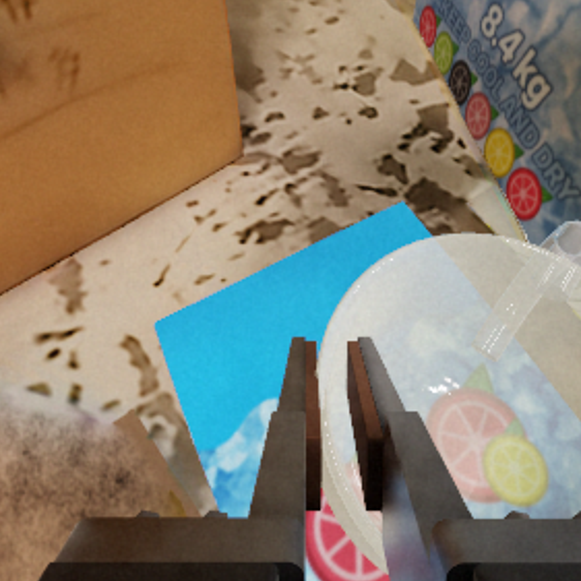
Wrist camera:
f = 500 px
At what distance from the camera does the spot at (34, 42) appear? 288 millimeters
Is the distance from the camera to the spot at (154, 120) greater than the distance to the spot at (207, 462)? yes
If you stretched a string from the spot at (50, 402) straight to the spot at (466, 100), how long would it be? 497 millimeters
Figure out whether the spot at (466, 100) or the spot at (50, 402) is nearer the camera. the spot at (50, 402)
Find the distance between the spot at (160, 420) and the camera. 410 millimeters
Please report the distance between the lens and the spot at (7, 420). 414 millimeters
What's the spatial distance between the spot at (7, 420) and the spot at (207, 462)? 272 millimeters
